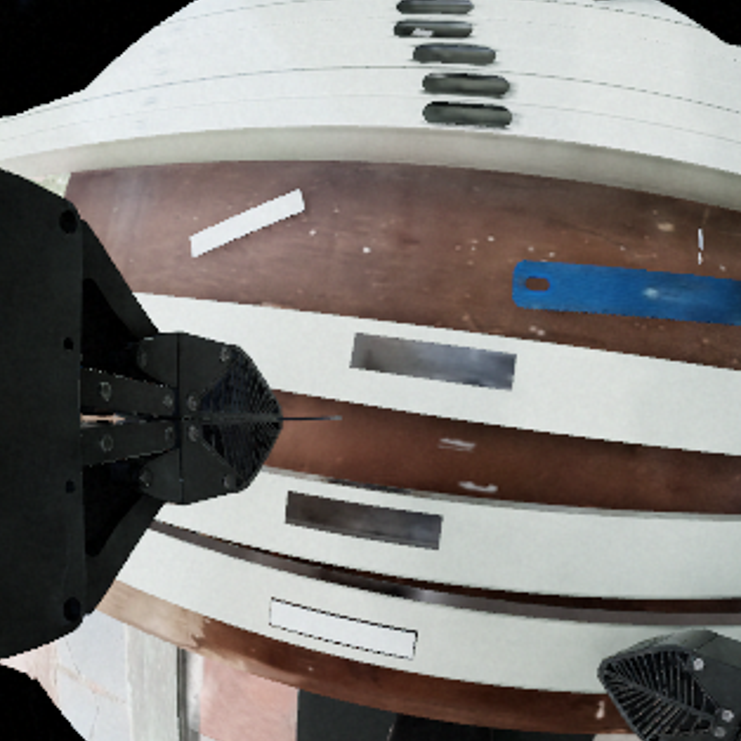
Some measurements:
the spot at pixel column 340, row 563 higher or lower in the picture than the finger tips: lower
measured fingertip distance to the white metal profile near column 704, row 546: 21.4 centimeters
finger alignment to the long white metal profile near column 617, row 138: right 15.9 centimeters, up 12.8 centimeters
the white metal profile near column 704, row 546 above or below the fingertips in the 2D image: below
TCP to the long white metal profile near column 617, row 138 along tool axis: 2.4 centimeters
